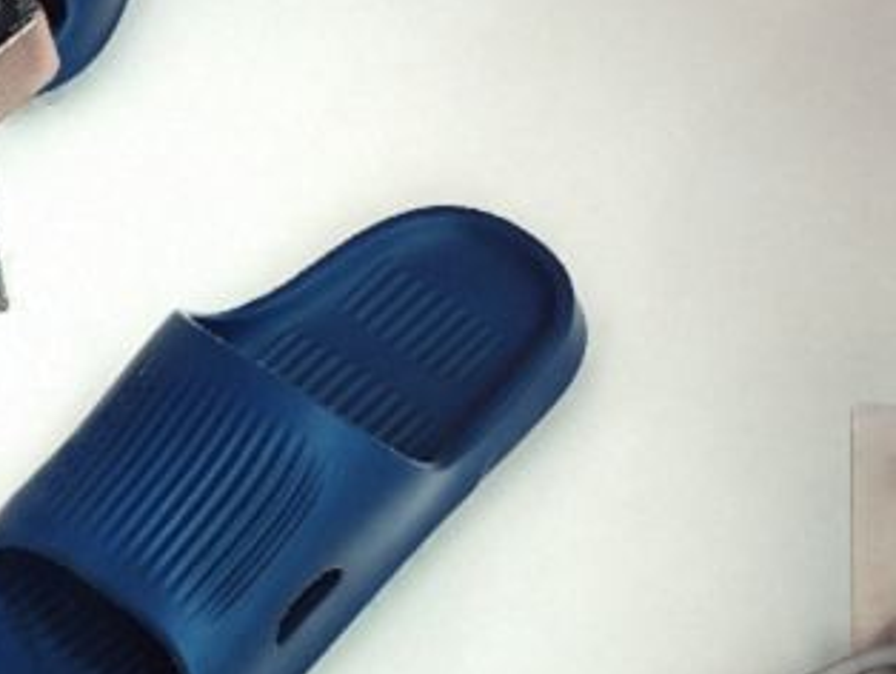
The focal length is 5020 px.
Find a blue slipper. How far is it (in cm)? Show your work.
Location: (141, 661)
Edge pixels: (123, 370), (371, 599)
Span in pixels = sqrt((371 - 123)**2 + (599 - 370)**2) = 338 px
True span ~ 10.8 cm
Depth = focal length * true span / span in pixels = 5020 * 10.8 / 338 = 160.4 cm
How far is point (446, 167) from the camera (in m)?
1.746
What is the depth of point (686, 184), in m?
1.742
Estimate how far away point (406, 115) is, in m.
1.762
